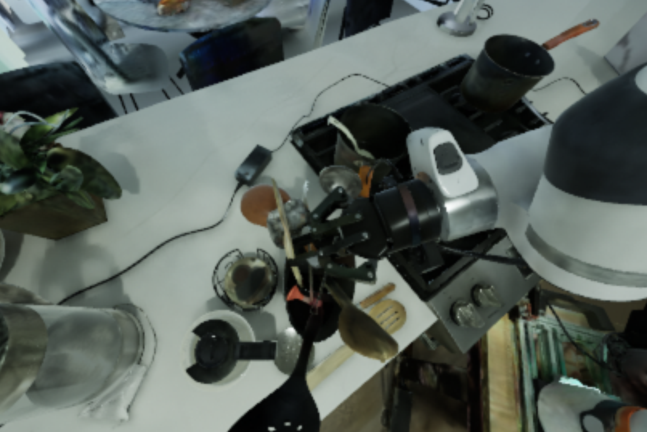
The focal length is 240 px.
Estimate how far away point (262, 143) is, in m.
0.694
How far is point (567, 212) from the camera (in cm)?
16.9
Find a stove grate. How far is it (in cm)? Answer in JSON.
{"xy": [405, 264], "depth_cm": 54.0}
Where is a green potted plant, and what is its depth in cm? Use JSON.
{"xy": [47, 187], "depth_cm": 45.1}
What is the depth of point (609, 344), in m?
0.630
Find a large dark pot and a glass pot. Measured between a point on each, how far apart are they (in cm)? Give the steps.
Large dark pot: at (492, 82), depth ≈ 67.5 cm
Glass pot: at (215, 346), depth ≈ 39.3 cm
Offset across the image ≈ 91.0 cm
Depth offset = 67.5 - 39.3 = 28.2 cm
Straight-line distance = √(offset across the image² + depth offset²) = √(91.0² + 28.2²) = 95.3 cm
